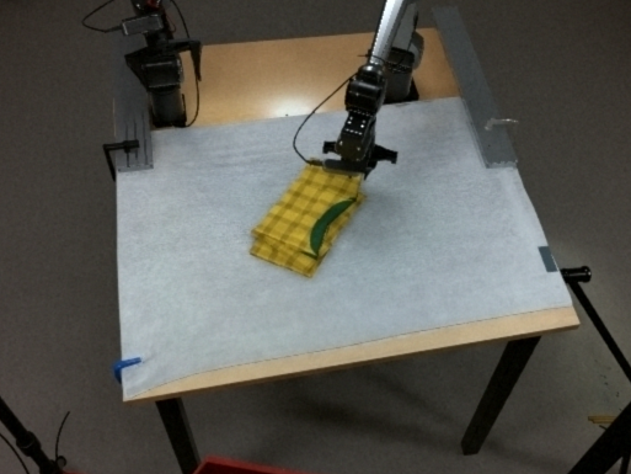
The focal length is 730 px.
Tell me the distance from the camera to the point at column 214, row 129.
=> 1.74m
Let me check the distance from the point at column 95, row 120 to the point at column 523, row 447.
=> 1.93m
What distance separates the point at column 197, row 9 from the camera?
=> 3.26m
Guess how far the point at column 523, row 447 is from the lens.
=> 2.08m
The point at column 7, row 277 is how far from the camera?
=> 2.40m
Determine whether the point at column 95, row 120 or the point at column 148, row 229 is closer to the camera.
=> the point at column 148, row 229
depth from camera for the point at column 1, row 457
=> 2.04m
